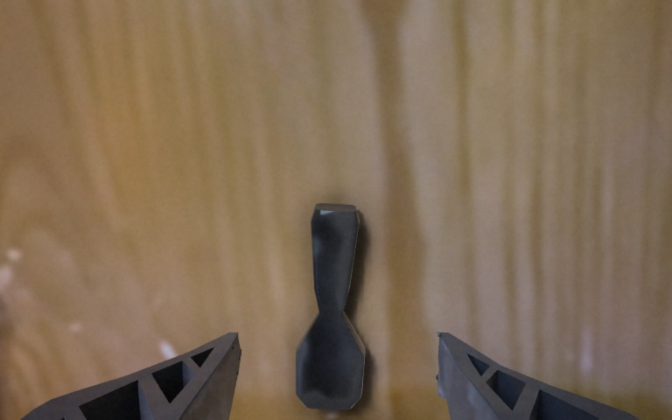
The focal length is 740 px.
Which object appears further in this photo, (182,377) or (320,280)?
(320,280)

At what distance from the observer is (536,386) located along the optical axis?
93 mm

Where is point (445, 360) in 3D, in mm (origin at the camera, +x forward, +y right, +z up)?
(112, 17, -23)

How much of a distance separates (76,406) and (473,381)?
0.05 meters

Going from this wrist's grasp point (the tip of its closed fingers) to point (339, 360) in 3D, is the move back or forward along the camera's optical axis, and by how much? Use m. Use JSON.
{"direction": "forward", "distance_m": 0.026}

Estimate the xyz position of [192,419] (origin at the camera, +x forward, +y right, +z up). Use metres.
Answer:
(0.084, -0.016, -0.024)

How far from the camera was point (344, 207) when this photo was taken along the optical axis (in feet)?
0.47

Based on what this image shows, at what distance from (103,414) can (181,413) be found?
12 millimetres

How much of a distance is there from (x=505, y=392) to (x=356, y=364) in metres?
0.05

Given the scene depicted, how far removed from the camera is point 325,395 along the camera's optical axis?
0.15 metres

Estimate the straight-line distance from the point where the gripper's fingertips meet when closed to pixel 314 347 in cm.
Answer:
2.7

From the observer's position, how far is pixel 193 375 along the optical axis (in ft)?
0.32

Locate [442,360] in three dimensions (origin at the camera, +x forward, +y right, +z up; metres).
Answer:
(0.115, 0.017, -0.023)

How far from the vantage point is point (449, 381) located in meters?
0.11

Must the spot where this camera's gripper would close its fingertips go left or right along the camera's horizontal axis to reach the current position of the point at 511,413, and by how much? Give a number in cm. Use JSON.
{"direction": "right", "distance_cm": 1.9}

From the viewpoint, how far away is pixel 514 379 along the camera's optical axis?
0.10 meters

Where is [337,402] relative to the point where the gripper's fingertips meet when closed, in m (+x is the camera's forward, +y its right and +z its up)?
(0.029, 0.000, -0.011)

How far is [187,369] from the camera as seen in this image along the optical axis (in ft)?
0.33

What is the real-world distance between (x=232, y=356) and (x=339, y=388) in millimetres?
45

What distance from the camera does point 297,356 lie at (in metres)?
0.15

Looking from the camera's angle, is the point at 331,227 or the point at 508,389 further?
the point at 331,227

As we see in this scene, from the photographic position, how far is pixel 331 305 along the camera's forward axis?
0.15 m

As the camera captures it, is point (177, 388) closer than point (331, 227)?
Yes

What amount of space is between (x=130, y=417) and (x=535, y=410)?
0.05 m
